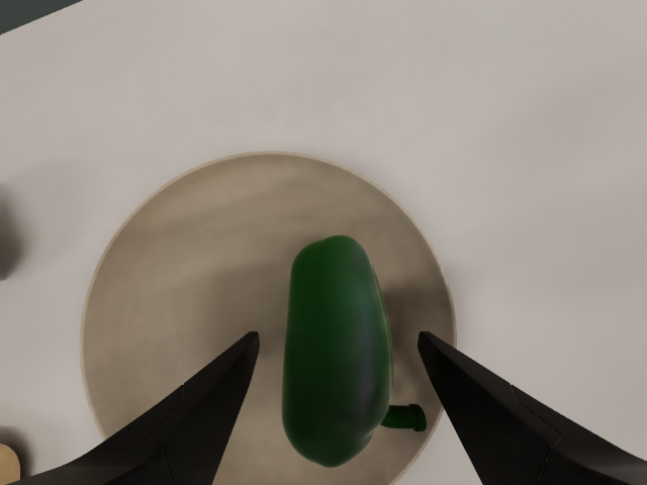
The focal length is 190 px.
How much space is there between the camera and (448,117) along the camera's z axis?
6.05 inches

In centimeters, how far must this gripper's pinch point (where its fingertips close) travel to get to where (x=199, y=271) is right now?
11.1

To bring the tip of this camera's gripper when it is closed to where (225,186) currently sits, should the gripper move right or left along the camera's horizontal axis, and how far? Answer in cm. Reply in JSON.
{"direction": "left", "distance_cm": 7.5}

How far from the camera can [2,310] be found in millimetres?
144

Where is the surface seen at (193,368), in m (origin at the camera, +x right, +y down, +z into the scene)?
(-0.093, 0.090, 0.138)

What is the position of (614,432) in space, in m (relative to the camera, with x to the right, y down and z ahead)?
(0.217, 0.142, 0.143)

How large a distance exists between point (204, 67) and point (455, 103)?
0.20 meters

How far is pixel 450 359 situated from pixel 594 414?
18.9 centimetres

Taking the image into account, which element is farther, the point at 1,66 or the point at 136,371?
the point at 1,66

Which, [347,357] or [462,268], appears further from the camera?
[462,268]

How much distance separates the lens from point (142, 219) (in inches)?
4.76

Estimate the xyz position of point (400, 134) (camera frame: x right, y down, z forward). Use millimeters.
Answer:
(61, -85, 153)

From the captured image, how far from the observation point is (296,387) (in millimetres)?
76

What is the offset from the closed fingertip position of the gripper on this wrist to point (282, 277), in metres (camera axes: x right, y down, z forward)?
(-0.038, -0.024, 0.045)

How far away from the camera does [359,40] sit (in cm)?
15.6

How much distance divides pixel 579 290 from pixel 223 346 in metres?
0.27

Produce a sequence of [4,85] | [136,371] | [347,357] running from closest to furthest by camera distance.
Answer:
1. [347,357]
2. [136,371]
3. [4,85]

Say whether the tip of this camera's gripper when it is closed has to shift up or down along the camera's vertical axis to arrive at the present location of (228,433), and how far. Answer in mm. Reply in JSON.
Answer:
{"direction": "down", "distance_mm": 20}

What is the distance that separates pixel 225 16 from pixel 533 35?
9.89 inches

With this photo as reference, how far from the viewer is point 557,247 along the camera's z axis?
149 millimetres

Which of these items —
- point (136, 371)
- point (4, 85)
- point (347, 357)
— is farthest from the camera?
point (4, 85)

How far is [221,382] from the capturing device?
0.212ft

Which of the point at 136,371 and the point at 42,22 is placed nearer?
the point at 136,371

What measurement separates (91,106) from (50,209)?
0.284ft

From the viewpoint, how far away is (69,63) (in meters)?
0.15

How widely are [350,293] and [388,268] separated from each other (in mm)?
73

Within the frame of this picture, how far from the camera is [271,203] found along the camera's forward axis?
0.14 meters
